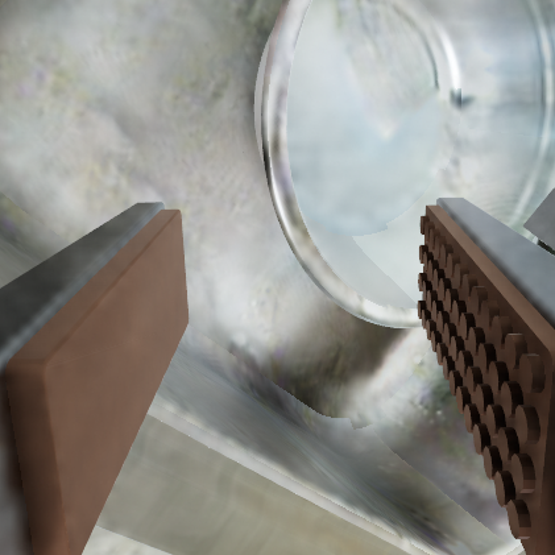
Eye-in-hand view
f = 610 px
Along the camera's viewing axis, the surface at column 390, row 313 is 332 millimetres out.
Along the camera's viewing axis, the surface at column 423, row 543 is 312 millimetres out.
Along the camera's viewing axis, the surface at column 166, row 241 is 89 millimetres out.
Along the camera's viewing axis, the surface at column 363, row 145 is 393 millimetres out.
